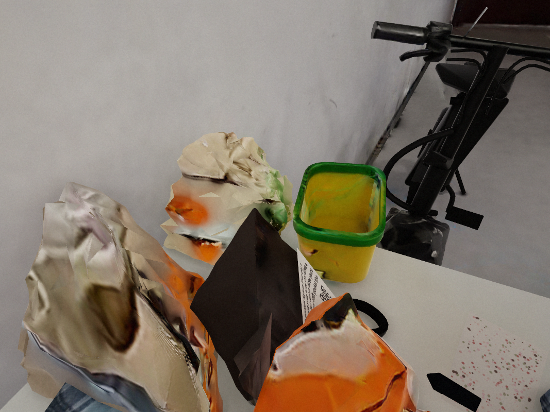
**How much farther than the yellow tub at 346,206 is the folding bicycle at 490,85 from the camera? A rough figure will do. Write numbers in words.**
twenty-one inches

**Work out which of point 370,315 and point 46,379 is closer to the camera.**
point 46,379

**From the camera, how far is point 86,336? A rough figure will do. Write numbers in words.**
ten inches

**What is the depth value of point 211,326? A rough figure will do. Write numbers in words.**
twelve inches

